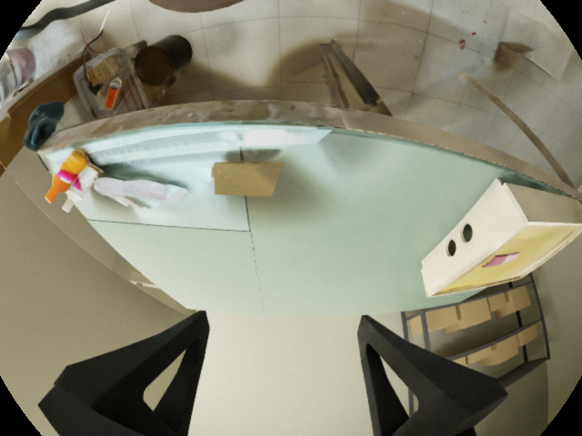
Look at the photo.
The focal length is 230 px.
What's the z-distance of the dark round canister at (158, 65) from the camera, in m? Answer in a sentence.
The depth is 0.582 metres.
I'd like the distance from the camera to the light tan wooden box at (542, 212). In m, please. Answer in a sentence.
Its depth is about 0.149 metres.
How much distance separates the camera from the spot at pixel (166, 178), in m? Tell me briefly.
Maybe 0.202 metres.
How far off is the small orange bottle at (78, 161) from whoever took this picture, in m? Answer in a sentence.
The camera is 0.157 metres from the small orange bottle at (78, 161).
Depth estimate for the spot at pixel (408, 127), please. In m, please. Tell me briefly.
Approximately 0.189 metres.
distance from camera to the pale blue strip at (223, 140), in m? Tell me briefly.
About 0.168 metres.
So how far away from us is the white rag at (170, 191) in this picture, in m? Tell me briefly.
Somewhere near 0.204 metres.
